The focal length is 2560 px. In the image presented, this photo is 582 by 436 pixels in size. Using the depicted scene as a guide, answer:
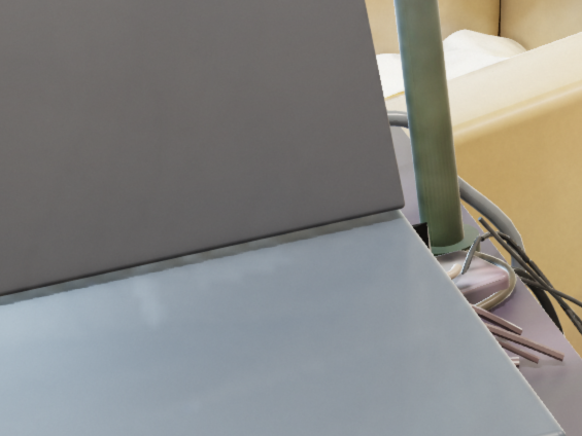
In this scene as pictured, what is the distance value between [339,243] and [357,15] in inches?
4.95

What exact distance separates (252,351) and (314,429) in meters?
0.10

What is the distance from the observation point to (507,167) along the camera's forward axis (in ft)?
6.73

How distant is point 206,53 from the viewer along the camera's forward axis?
1393mm

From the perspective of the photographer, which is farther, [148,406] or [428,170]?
[428,170]

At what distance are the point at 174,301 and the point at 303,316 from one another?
0.08 metres

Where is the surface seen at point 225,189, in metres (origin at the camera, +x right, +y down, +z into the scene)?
(-0.036, -0.016, 1.400)

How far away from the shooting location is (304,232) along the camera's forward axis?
142.1 centimetres

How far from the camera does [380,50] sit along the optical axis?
276.5cm

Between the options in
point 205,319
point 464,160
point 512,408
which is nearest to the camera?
point 512,408

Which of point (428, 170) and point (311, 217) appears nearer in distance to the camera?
point (311, 217)

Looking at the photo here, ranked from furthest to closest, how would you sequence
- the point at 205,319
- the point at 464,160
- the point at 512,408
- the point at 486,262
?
the point at 464,160 > the point at 486,262 > the point at 205,319 > the point at 512,408

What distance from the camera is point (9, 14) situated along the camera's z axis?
54.06 inches

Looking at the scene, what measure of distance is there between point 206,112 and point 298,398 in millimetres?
216

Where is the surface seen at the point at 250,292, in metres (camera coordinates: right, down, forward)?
(-0.021, 0.040, 1.360)

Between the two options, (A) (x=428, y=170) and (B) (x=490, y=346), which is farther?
(A) (x=428, y=170)

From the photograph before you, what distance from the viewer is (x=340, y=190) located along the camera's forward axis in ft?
4.63

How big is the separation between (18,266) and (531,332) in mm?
353

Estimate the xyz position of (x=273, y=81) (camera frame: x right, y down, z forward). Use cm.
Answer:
(-1.0, -7.5, 140.1)

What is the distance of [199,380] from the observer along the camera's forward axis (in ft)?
4.18

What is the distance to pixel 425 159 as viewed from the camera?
64.99 inches

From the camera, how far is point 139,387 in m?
1.28

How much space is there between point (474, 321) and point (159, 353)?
6.37 inches
